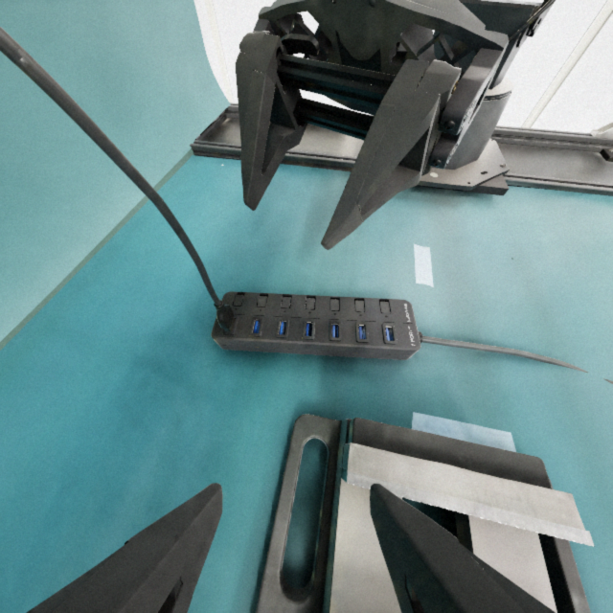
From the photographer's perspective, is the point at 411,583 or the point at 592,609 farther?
the point at 592,609

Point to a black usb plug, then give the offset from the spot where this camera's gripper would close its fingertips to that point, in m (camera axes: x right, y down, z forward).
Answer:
[226,320], offset (-0.054, -0.056, 0.079)

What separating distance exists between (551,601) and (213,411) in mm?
200

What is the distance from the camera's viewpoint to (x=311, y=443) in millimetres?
156

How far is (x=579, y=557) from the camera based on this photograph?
0.13 meters

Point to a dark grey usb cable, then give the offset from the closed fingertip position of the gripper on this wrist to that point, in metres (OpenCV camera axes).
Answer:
[26, 66], offset (-0.057, -0.118, -0.031)

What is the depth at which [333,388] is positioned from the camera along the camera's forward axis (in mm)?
176

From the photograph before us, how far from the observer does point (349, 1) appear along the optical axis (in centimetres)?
11.0

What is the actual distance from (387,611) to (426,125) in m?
0.22

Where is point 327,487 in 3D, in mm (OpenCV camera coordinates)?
(13, 111, 135)

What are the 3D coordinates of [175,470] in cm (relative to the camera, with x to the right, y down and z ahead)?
(-8.8, 11.1, 14.8)

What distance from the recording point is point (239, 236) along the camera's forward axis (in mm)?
269

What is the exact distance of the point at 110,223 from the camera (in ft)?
0.87

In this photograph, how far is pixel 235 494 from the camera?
0.14 metres

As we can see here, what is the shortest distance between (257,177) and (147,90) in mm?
301

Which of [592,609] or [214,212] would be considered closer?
[592,609]

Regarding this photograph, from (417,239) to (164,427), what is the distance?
0.31 metres

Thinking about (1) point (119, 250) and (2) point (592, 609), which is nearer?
(2) point (592, 609)

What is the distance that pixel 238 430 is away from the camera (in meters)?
0.16

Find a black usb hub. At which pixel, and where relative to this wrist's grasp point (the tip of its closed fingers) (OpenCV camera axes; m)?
(388, 329), offset (0.070, -0.047, 0.100)
